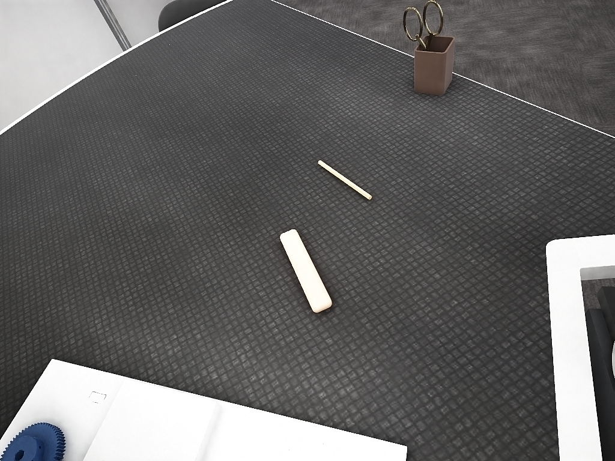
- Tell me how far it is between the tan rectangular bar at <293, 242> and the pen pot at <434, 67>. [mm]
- 334 mm
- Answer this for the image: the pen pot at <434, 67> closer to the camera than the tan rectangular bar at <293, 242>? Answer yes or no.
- no
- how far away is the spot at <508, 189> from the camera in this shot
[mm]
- 471 mm
